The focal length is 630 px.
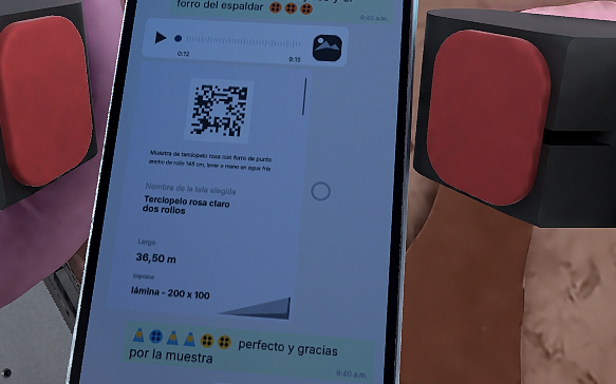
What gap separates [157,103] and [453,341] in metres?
0.188

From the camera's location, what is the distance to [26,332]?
85.1 centimetres

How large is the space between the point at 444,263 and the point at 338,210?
157 millimetres

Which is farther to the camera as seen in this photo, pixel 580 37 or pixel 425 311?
pixel 425 311

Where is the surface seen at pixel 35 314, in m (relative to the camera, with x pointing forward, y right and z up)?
(0.857, -0.371, -0.167)

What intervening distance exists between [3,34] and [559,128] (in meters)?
0.108

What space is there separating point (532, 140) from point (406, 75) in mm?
48

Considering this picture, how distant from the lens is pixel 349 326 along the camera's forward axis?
0.147 meters

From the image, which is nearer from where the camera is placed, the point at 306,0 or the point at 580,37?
the point at 580,37

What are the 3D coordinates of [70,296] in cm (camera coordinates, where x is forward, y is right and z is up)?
(99.6, -37.6, -16.6)

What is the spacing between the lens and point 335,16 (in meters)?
0.165

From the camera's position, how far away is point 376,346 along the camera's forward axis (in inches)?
5.75

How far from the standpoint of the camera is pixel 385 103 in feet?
0.520

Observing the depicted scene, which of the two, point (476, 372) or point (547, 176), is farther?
point (476, 372)

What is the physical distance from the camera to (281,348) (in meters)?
0.147

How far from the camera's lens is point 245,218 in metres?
0.154

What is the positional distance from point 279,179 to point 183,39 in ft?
0.152

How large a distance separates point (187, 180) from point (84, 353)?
1.89 inches

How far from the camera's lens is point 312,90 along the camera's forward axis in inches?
6.32

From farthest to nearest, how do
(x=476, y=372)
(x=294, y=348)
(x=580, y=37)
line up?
(x=476, y=372), (x=294, y=348), (x=580, y=37)

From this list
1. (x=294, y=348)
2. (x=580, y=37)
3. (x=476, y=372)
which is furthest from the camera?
(x=476, y=372)

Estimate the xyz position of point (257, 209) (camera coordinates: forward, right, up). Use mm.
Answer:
(155, -12, -4)

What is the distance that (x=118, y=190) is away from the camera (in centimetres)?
15.8
